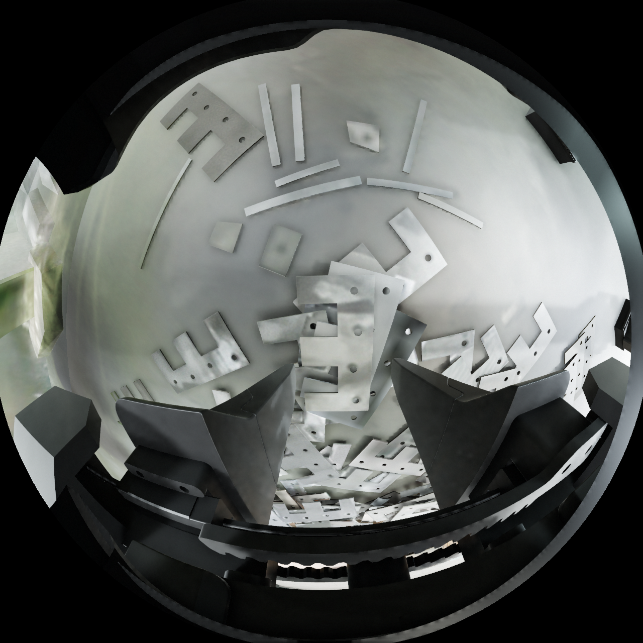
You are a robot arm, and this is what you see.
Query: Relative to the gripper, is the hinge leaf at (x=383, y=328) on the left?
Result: no
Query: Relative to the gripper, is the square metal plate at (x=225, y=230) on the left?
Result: yes
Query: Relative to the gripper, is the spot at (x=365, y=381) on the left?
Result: no
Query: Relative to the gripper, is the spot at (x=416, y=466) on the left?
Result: no
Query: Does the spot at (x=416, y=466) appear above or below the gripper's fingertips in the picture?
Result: below
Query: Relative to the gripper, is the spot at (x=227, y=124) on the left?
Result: yes
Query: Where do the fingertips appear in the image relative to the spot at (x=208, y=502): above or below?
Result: above
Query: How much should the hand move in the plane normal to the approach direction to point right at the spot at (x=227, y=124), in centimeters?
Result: left 8.0 cm, then up 16.1 cm
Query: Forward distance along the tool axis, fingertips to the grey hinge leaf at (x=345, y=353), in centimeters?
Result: 4.2 cm
